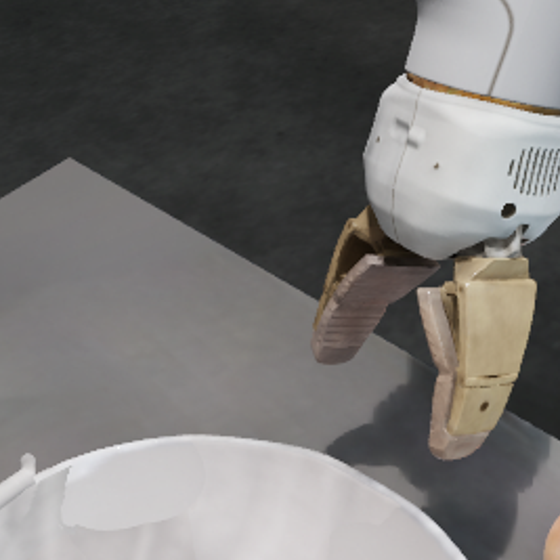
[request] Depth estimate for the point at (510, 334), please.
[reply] 17 in
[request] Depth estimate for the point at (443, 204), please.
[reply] 16 in
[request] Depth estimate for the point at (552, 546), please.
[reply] 20 in
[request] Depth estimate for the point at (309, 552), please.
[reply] 20 in
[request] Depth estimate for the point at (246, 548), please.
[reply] 20 in
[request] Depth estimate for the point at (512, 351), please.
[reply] 17 in
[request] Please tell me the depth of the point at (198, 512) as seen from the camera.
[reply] 21 in
